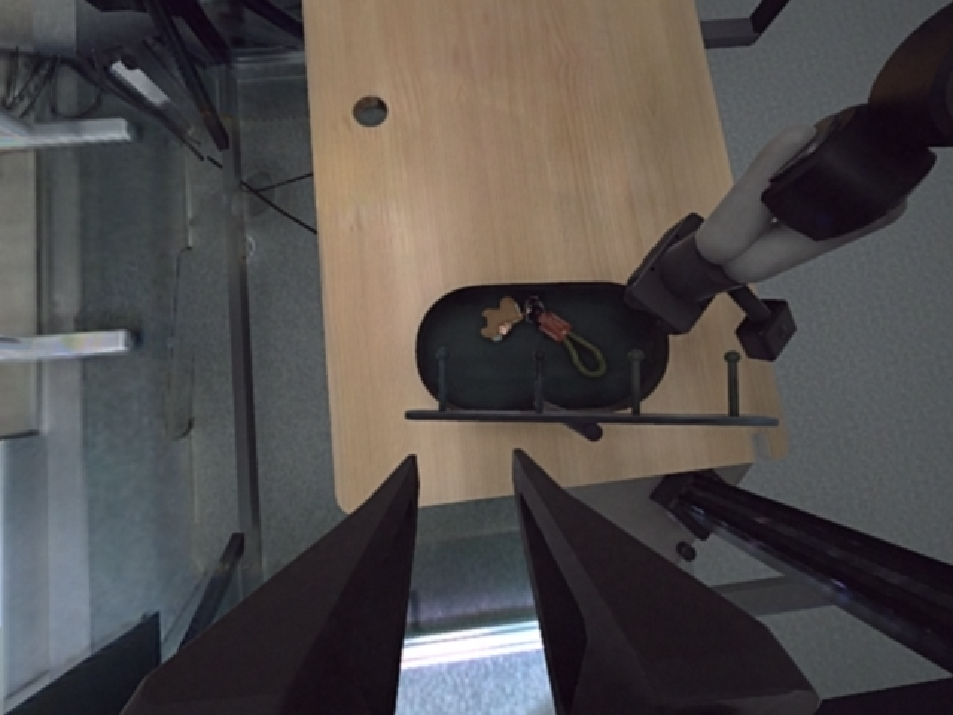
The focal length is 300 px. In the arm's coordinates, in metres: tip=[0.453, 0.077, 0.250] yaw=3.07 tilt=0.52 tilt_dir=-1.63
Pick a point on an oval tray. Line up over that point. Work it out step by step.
Oval tray: pixel (499, 370)
Going straight down, the gripper lands at: (466, 413)
Error right in the image: about 0.045 m
Error up in the image: about 0.049 m
Image right, in the arm's axes = (cos(yaw), sin(yaw)) = (cos(3.07), sin(3.07)) = (-0.997, 0.072)
Image up, in the arm's axes = (-sin(yaw), cos(yaw)) = (-0.072, -0.997)
Move = error right * image right + error up * image up = 0.045 * (-0.997, 0.072) + 0.049 * (-0.072, -0.997) = (-0.048, -0.046) m
New position = tip + move = (0.453, 0.077) + (-0.048, -0.046) = (0.405, 0.031) m
Length of the move = sqrt((-0.048)^2 + (-0.046)^2) = 0.066 m
Already lined up (within 0.02 m)? 0.066 >= 0.02, so no
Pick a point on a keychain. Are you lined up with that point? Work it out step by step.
Keychain: pixel (504, 318)
Going straight down, the gripper lands at: (466, 413)
Error right in the image: about 0.052 m
Error up in the image: about 0.114 m
Image right, in the arm's axes = (cos(yaw), sin(yaw)) = (cos(3.07), sin(3.07)) = (-0.997, 0.072)
Image up, in the arm's axes = (-sin(yaw), cos(yaw)) = (-0.072, -0.997)
Move = error right * image right + error up * image up = 0.052 * (-0.997, 0.072) + 0.114 * (-0.072, -0.997) = (-0.060, -0.110) m
New position = tip + move = (0.453, 0.077) + (-0.060, -0.110) = (0.393, -0.033) m
Length of the move = sqrt((-0.060)^2 + (-0.110)^2) = 0.125 m
Lined up (within 0.02 m)? 0.125 >= 0.02, so no
